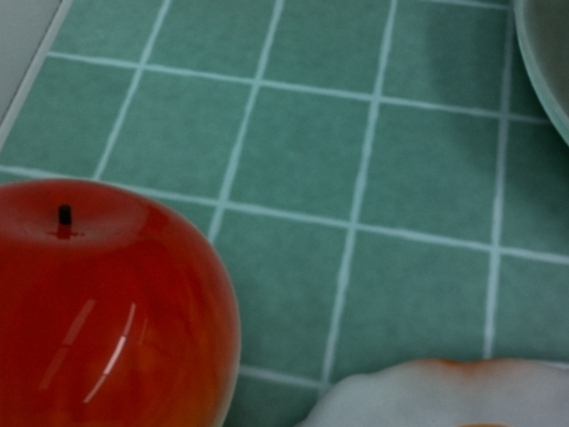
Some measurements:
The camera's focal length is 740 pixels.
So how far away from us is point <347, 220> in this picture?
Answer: Its depth is about 8 in.
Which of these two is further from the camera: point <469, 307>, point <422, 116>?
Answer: Point <422, 116> is further.
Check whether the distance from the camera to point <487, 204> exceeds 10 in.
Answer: no
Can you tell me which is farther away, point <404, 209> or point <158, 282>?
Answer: Point <404, 209>.
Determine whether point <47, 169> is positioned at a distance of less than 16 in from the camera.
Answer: yes
